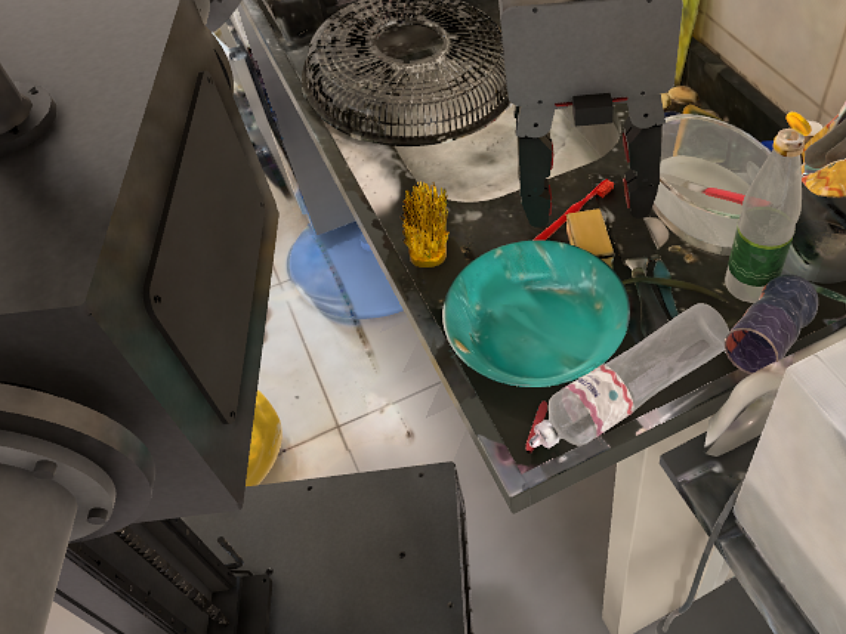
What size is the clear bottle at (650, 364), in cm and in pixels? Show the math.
True size: about 23.0 cm
Edge pixels: (554, 429), (722, 317)
Size in pixels = sqrt((722 - 554)^2 + (429 - 317)^2) = 202 px
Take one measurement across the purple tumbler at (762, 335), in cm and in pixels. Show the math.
True size: about 13.0 cm
Edge pixels: (737, 367), (805, 281)
Size in pixels = sqrt((805 - 737)^2 + (367 - 281)^2) = 110 px
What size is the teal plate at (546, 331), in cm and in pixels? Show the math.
True size: about 22.1 cm
Edge pixels: (442, 314), (629, 314)
Size in pixels = 629 - 442 = 187 px
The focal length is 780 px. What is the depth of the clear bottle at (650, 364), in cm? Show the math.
Depth = focal length * true size / size in pixels = 780 * 23.0 / 202 = 88.8 cm
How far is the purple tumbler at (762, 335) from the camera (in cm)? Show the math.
Depth = focal length * true size / size in pixels = 780 * 13.0 / 110 = 92.2 cm
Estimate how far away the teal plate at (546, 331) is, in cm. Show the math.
Depth = focal length * true size / size in pixels = 780 * 22.1 / 187 = 92.2 cm
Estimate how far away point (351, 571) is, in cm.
128.8
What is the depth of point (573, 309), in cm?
96.5
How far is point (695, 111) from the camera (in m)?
1.16
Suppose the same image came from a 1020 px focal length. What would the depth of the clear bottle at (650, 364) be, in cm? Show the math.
Depth = focal length * true size / size in pixels = 1020 * 23.0 / 202 = 116.1 cm
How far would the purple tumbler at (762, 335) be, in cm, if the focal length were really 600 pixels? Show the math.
Depth = focal length * true size / size in pixels = 600 * 13.0 / 110 = 70.9 cm
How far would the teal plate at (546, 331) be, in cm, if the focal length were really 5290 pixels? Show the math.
Depth = focal length * true size / size in pixels = 5290 * 22.1 / 187 = 625.2 cm
